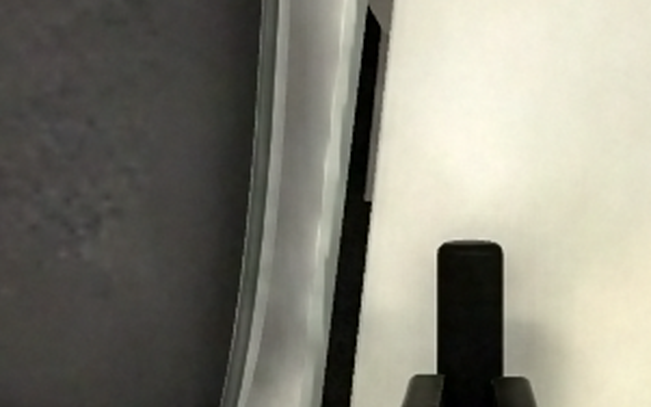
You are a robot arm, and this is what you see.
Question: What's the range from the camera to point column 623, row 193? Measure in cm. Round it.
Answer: around 13 centimeters

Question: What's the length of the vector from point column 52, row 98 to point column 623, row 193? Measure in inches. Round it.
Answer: around 5 inches

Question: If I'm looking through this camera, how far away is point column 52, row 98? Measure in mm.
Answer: around 158 millimeters

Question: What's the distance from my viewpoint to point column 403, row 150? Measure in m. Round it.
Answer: around 0.15 meters

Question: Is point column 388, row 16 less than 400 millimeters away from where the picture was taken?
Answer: no

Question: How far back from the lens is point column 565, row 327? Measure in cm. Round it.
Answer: around 14 centimeters

